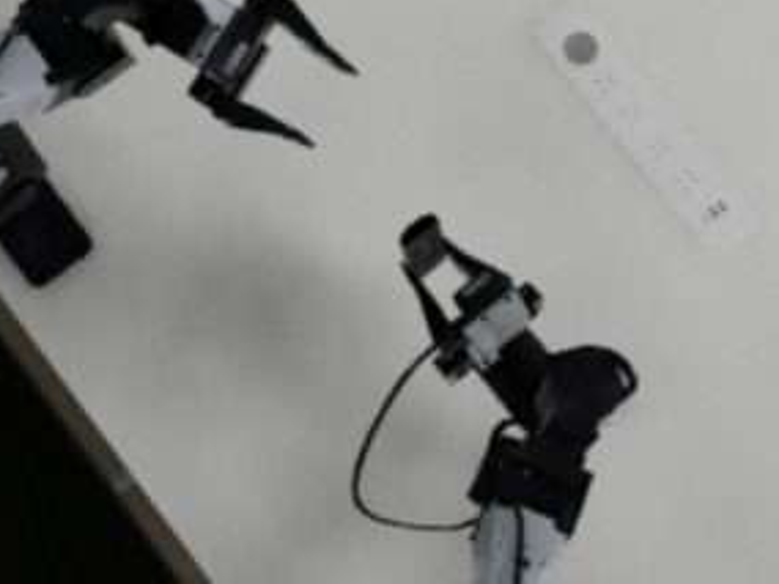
Input: What's the physical length of the white socket strip at (x=698, y=179) in cm?
Output: 29cm.
Input: How wide is the white socket strip at (x=698, y=179), so I know how far to open the claw in cm?
Output: 6cm.
Input: Not the pixel distance, the real one: how far is the white socket strip at (x=698, y=179) from the black remote control at (x=415, y=250) in cm?
Output: 40cm.
